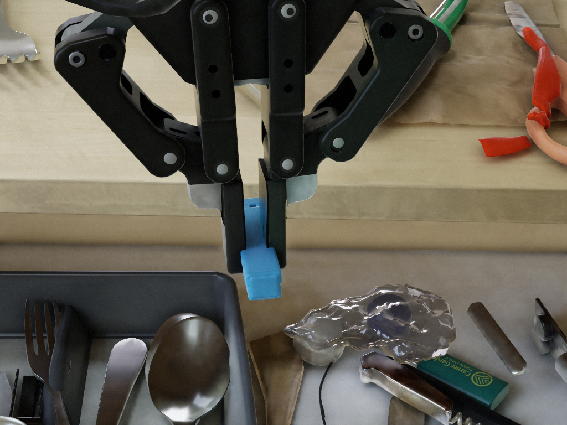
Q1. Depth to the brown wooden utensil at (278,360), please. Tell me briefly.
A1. Close to 77.4 cm.

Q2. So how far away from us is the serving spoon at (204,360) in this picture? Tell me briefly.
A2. I'd say 74.7 cm.

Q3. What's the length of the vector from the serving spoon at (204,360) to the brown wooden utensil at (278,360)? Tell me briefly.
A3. Roughly 5.3 cm in a straight line.

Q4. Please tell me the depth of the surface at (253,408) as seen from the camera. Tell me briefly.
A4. It's about 67.7 cm away.

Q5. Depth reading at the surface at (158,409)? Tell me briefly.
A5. Somewhere near 71.3 cm.

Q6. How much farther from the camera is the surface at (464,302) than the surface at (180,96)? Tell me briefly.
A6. Approximately 15.8 cm.

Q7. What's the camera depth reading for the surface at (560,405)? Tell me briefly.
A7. Roughly 75.6 cm from the viewpoint.

